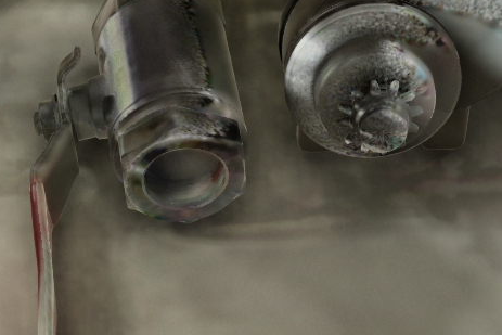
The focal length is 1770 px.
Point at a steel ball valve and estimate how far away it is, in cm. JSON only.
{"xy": [183, 138], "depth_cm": 54.4}
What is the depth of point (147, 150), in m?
0.545
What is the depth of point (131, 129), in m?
0.554
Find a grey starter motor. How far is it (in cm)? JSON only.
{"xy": [416, 14], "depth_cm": 54.6}
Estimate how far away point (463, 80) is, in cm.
56.6
